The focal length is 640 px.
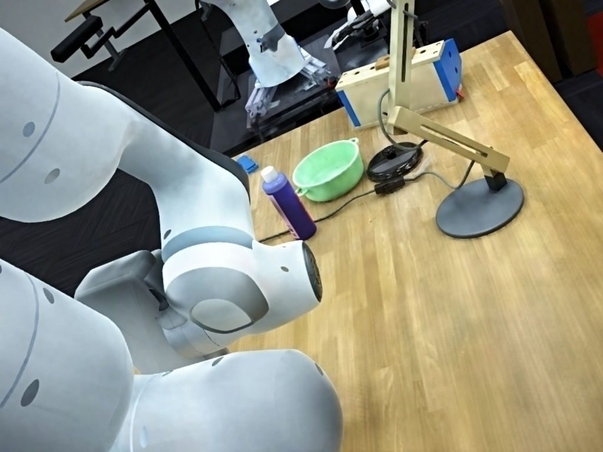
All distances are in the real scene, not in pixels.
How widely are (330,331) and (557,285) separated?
0.35m

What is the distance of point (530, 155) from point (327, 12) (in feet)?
4.26

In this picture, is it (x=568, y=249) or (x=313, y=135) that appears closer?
(x=568, y=249)

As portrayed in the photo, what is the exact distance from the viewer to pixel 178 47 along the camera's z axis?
1.98 metres

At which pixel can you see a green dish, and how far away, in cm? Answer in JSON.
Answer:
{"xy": [343, 158], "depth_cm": 140.8}

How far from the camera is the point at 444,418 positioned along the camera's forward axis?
0.79m

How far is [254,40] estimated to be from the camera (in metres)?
1.77

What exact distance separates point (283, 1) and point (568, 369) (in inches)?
80.30

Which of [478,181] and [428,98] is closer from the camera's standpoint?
[478,181]

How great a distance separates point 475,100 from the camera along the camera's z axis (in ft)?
4.46

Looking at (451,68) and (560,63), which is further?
(560,63)

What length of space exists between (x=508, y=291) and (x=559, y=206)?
18.1 cm

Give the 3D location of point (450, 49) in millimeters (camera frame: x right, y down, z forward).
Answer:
(327, -388, 1403)

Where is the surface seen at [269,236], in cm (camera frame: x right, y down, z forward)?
(-6.7, 2.1, 133.6)

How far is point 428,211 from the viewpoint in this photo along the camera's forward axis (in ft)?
3.73

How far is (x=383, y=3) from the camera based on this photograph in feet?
4.68

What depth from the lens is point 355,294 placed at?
1.06 meters

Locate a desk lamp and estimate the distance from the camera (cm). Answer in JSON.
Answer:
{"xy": [496, 197], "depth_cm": 106.3}

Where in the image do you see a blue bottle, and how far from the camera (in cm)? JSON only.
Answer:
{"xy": [288, 210], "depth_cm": 121.4}

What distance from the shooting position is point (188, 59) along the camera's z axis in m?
2.00
